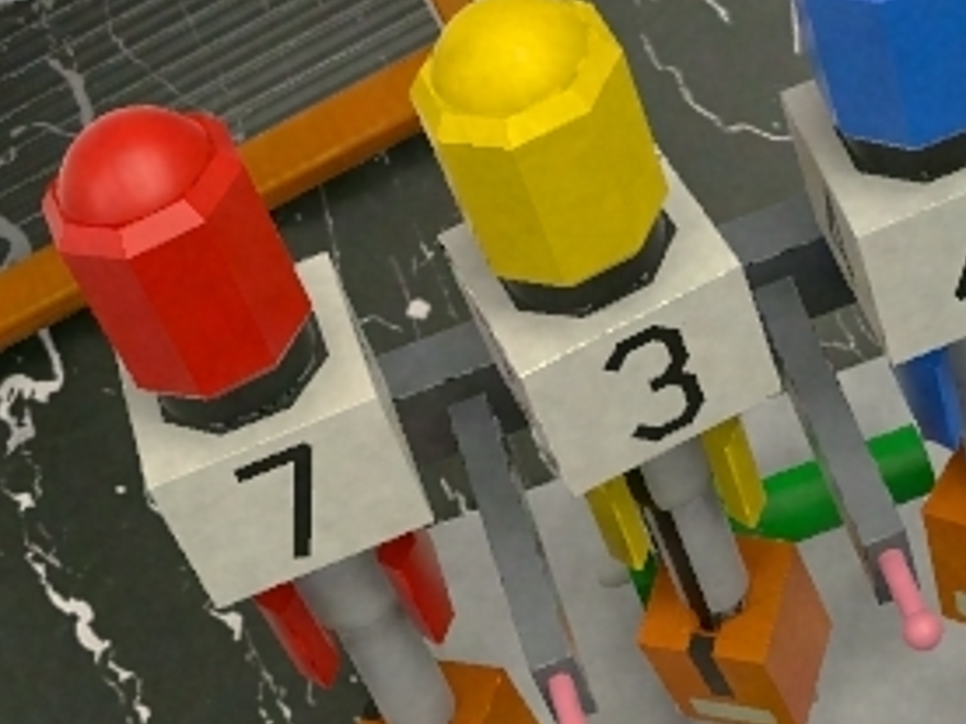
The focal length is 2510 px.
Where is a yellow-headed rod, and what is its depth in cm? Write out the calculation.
Pixel: (537, 180)
Opposite edges: (452, 189), (639, 107)
Apparent size = √((639 - 452)² + (189 - 107)²) = 204 px
Real size ≈ 3.6 cm
Depth = focal length × real size / apparent size = 2510 × 3.6 / 204 = 44.3 cm
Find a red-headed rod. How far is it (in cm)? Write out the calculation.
Pixel: (183, 204)
Opposite edges: (106, 115), (255, 413)
Apparent size = √((255 - 106)² + (413 - 115)²) = 333 px
Real size ≈ 6.2 cm
Depth = focal length × real size / apparent size = 2510 × 6.2 / 333 = 46.7 cm
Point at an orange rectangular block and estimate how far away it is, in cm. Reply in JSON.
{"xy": [715, 683], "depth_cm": 57.3}
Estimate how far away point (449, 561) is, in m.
0.690
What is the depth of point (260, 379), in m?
0.464
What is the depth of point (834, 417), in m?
0.511
